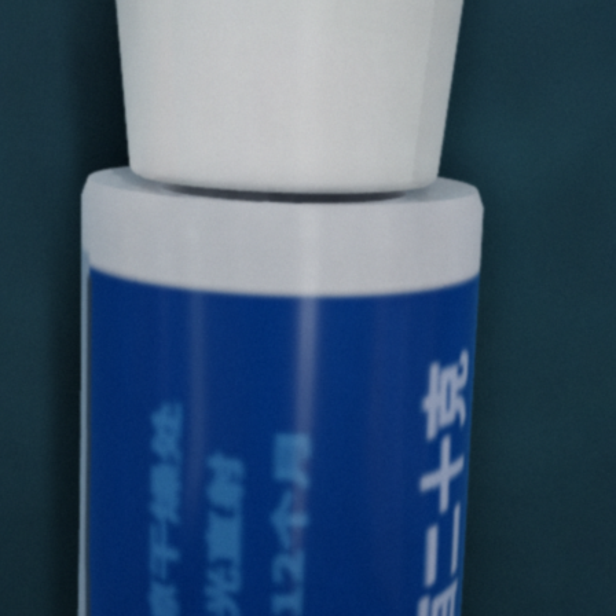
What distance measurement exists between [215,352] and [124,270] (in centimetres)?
1.1

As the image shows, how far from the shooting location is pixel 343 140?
0.108m

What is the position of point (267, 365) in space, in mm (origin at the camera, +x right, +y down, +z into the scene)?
(-3, 4, 105)

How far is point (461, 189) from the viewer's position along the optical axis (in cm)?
12.1

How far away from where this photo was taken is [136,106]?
113 millimetres

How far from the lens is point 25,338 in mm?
146

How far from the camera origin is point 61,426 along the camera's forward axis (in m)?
0.147

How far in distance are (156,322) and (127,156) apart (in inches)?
1.62

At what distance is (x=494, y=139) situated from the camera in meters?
0.145

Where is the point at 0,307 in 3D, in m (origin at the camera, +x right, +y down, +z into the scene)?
(-0.033, 0.000, 0.146)

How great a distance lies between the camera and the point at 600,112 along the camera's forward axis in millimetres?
144

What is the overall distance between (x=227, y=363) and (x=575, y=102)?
0.190 ft

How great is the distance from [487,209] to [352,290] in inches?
1.71

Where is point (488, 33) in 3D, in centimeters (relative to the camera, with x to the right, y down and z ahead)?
(1.9, -2.8, 14.4)

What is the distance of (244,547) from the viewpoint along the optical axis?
0.107 metres

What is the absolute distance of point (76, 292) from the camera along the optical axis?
146 mm
